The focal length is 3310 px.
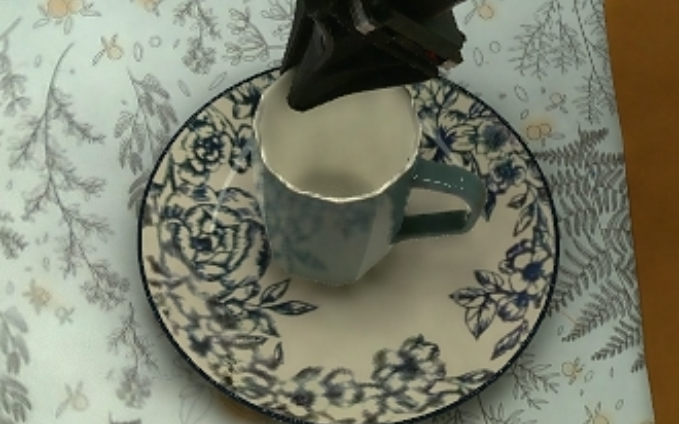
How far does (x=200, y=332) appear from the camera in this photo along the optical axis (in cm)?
169.1

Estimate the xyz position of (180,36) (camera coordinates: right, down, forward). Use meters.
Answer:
(-0.086, -0.095, 1.793)

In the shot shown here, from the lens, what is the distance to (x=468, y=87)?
5.847ft

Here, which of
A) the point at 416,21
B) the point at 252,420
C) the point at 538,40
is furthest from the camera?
the point at 538,40

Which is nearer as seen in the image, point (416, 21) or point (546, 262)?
point (416, 21)

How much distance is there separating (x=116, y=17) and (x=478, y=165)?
0.711 ft

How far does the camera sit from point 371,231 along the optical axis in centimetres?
164.6

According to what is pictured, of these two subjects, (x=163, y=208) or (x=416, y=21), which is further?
(x=163, y=208)

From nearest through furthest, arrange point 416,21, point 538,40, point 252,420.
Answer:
point 416,21, point 252,420, point 538,40

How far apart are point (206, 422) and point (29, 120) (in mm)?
201

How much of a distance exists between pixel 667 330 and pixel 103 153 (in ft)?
1.021

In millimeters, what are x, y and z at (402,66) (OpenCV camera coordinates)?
(31, -71, 1628)

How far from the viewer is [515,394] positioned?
1.697 metres

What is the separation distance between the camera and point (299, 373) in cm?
169.0

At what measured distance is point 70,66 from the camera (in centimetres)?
178.2

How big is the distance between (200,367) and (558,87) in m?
0.263

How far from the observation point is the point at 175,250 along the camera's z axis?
171.5 centimetres

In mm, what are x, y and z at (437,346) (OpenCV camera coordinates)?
(50, 69, 1700)

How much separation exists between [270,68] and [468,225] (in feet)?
0.542

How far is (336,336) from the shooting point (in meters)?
1.702

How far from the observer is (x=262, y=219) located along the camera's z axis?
1.733m

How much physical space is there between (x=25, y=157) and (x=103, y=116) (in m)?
0.048

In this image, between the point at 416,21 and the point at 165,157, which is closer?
the point at 416,21
